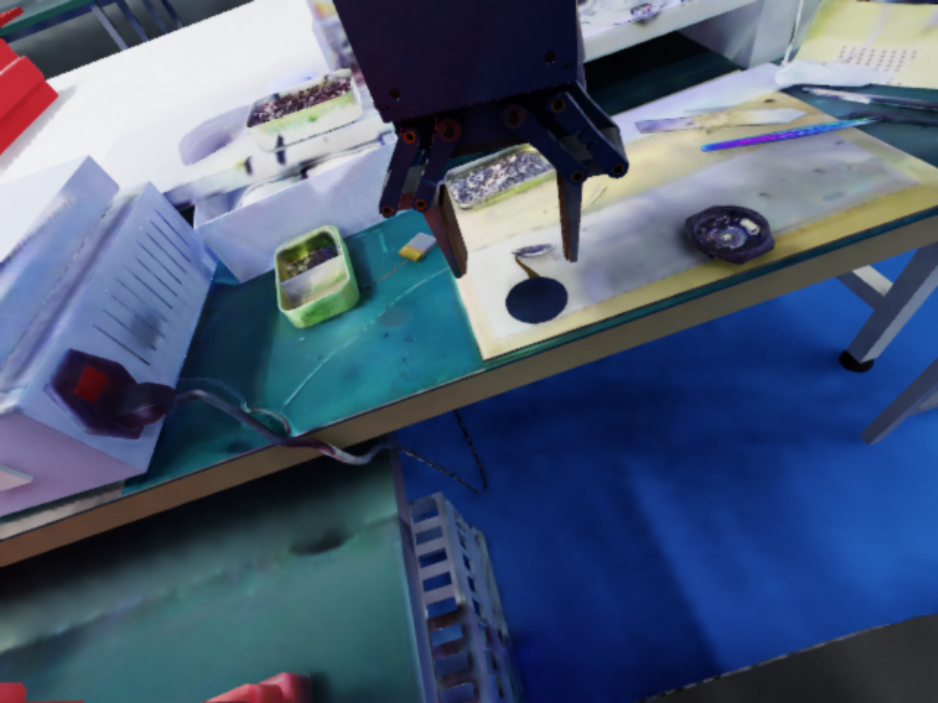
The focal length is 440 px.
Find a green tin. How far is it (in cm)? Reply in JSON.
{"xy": [301, 290], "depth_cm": 37.2}
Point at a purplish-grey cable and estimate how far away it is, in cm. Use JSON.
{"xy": [214, 399], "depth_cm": 28.4}
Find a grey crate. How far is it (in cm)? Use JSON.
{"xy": [487, 596], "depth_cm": 79.8}
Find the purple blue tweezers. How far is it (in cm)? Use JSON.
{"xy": [814, 128], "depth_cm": 34.2}
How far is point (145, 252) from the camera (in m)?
0.337
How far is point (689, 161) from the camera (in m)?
0.360
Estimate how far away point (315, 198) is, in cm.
38.2
